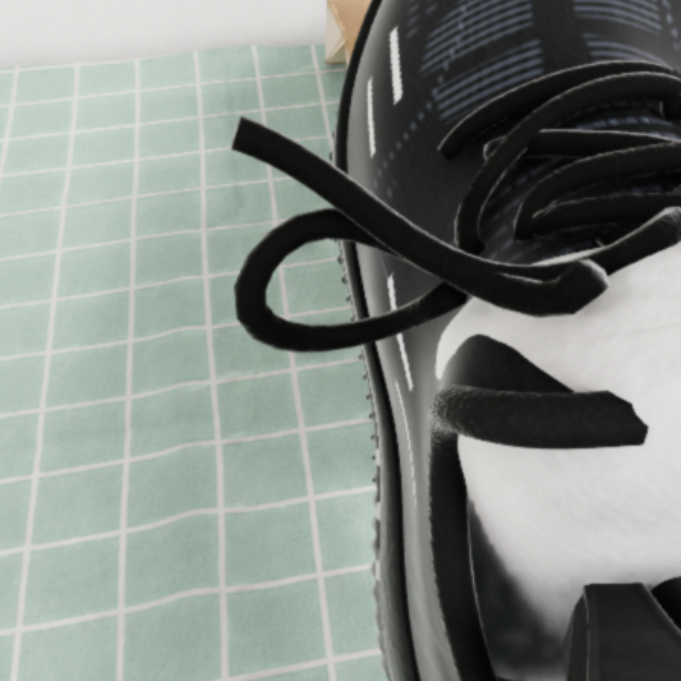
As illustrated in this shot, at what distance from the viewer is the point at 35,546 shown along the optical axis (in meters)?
0.31

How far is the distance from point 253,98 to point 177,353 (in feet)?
0.80

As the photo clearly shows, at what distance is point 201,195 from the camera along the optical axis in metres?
0.45

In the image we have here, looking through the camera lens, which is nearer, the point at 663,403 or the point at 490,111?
the point at 663,403

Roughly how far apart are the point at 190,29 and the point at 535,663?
1.895 ft

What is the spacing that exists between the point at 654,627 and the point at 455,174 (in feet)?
0.27

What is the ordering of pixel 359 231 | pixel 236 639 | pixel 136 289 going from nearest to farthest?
pixel 359 231, pixel 236 639, pixel 136 289

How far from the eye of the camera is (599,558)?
7.2cm

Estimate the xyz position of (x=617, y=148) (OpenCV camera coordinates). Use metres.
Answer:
(0.041, -0.028, 0.092)

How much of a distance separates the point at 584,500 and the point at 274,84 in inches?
20.44

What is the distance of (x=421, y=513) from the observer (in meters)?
0.10

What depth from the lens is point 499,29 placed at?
12.8 cm

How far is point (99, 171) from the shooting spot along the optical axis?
47.6cm

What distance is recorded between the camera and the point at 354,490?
1.049 ft

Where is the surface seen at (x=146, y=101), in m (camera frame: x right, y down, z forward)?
(-0.152, -0.187, 0.521)

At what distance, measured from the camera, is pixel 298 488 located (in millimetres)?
322

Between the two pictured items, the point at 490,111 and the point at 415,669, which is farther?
the point at 415,669
